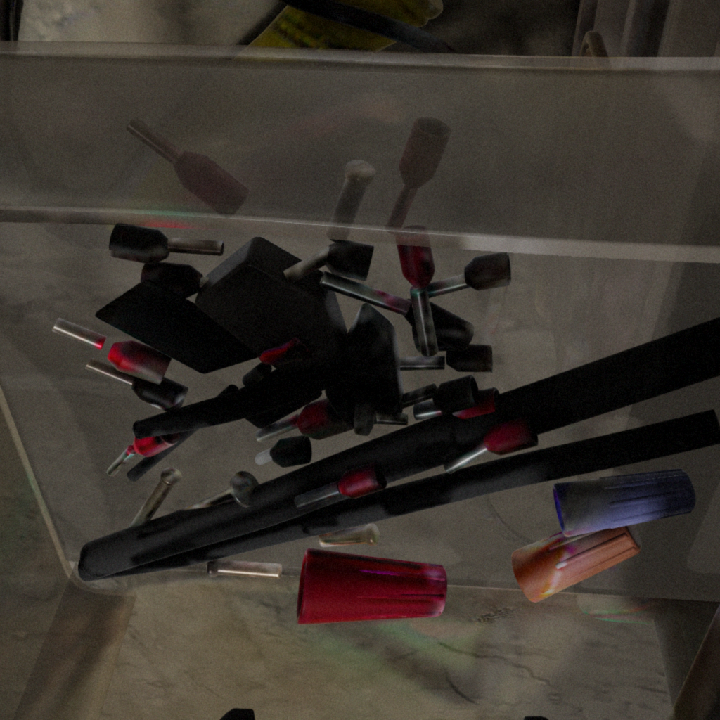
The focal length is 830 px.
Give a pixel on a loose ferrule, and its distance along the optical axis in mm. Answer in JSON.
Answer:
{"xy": [472, 361], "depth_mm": 115}

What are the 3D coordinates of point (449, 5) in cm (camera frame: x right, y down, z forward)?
(2.0, -8.1, 19.0)

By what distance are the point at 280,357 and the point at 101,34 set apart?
129 millimetres

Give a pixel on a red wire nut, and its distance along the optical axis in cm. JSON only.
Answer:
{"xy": [375, 582], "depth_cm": 14.5}

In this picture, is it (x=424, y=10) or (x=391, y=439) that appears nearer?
(x=391, y=439)

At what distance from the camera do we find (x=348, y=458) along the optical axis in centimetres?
13.0

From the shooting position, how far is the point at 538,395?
11.8cm

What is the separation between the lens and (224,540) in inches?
5.71

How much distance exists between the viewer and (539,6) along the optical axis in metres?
0.189

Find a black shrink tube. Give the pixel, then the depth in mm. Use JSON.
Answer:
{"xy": [635, 380], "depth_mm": 113}

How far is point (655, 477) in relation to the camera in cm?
12.9

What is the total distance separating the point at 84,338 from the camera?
0.120 m

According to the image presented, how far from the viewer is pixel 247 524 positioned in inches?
5.43

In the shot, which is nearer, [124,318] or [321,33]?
[124,318]

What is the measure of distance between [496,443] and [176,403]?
1.87 inches

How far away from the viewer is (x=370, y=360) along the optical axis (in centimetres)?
11.6

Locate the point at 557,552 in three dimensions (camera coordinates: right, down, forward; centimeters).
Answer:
(3.3, 3.2, 13.8)

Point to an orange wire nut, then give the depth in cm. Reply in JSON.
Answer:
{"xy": [566, 565], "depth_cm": 13.8}

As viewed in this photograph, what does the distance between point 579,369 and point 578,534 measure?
3.1cm

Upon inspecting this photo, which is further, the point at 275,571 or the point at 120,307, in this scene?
the point at 275,571

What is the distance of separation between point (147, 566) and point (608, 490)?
81 mm
